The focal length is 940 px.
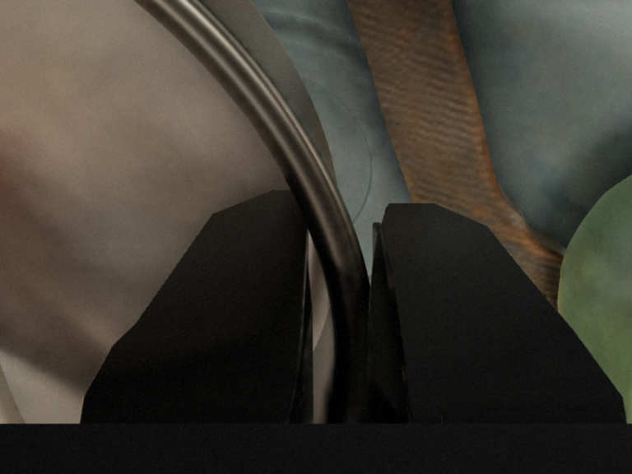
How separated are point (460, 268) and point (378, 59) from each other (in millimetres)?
91

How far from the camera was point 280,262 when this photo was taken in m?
0.079

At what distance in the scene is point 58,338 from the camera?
0.410 feet

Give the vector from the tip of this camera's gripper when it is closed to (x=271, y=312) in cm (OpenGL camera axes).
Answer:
(-0.5, 0.0, 2.7)

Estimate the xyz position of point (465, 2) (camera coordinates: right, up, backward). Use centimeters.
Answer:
(2.6, 4.1, -16.6)

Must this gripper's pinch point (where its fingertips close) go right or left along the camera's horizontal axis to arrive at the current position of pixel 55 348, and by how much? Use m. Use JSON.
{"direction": "left", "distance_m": 0.037}

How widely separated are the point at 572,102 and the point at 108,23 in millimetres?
102

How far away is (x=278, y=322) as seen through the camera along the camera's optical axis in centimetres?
7.1

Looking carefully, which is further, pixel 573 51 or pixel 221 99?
pixel 573 51

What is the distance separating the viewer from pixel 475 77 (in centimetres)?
17.3

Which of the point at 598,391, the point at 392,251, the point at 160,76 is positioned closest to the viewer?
the point at 598,391

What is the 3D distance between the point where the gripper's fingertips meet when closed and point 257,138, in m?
0.020

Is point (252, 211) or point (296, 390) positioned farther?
point (252, 211)

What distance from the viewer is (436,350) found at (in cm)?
6.7

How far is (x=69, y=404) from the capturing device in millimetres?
131

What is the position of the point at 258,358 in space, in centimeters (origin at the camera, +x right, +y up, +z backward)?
(-0.4, -0.8, -6.6)

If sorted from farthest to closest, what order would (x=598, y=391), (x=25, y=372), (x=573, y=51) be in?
(x=573, y=51) → (x=25, y=372) → (x=598, y=391)

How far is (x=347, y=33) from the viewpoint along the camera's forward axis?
0.169 m

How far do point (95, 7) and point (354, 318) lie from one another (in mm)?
45

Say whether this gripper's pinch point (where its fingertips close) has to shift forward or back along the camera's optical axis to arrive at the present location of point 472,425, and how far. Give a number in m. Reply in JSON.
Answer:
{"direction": "back", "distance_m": 0.073}

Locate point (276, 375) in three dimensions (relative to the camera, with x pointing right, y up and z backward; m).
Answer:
(-0.003, -0.009, -0.064)

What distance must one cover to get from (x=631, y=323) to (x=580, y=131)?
0.044 metres

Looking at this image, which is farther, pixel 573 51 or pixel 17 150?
pixel 573 51

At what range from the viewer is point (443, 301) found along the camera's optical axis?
7.4 centimetres

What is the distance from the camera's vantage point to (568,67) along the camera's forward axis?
0.563 ft

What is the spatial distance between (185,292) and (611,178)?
0.129 metres
